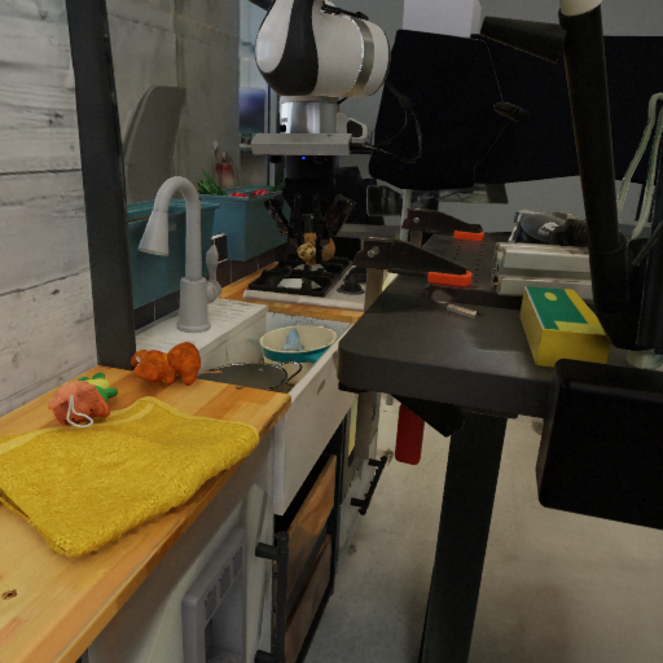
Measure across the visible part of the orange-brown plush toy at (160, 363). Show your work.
Real size ≈ 8.2 cm
Edge pixels: (131, 363), (200, 363)
Apparent size = 200 - 131 = 69 px
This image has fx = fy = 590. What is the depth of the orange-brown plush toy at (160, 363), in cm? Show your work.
Distance = focal length * real size / apparent size = 590 * 8.2 / 69 = 70.1 cm
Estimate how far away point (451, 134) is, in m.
1.651
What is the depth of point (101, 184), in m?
0.646
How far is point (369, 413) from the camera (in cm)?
58.8
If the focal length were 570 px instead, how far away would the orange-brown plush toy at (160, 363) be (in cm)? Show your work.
Distance = focal length * real size / apparent size = 570 * 8.2 / 69 = 67.7 cm
